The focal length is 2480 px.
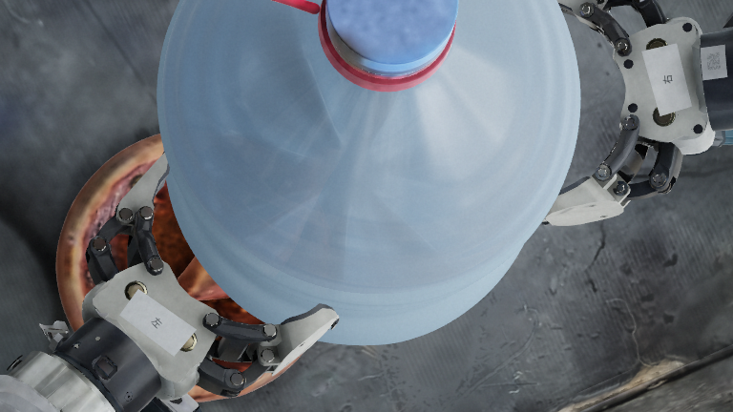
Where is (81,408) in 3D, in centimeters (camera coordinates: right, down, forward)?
(-15.4, 10.9, 133.7)

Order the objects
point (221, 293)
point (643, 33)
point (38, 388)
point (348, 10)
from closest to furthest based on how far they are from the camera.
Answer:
point (348, 10) < point (38, 388) < point (643, 33) < point (221, 293)

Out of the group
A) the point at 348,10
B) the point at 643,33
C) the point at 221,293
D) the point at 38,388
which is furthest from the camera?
the point at 221,293

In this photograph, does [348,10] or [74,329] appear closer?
[348,10]

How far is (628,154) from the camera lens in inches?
55.69

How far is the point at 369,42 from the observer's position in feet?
3.931

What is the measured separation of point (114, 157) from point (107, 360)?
0.368m

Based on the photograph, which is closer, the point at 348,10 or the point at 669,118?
the point at 348,10

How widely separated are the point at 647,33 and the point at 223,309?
1.365 feet

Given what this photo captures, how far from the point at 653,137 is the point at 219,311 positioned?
406 millimetres

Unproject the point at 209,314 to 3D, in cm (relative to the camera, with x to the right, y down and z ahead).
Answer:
(-8.8, 6.0, 138.5)

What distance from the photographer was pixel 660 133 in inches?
55.74

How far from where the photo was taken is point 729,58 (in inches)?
55.24

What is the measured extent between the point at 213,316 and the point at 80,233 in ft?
1.081

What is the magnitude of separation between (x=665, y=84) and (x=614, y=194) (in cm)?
6.9

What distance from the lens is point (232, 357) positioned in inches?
55.83

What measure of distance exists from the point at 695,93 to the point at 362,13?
28.7 centimetres

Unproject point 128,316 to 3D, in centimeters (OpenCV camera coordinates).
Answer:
(-13.2, 6.1, 138.0)

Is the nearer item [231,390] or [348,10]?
[348,10]

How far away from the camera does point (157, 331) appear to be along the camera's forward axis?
4.530ft

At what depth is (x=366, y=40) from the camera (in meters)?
1.198

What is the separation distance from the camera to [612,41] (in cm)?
142.7

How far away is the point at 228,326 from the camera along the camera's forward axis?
1384 mm
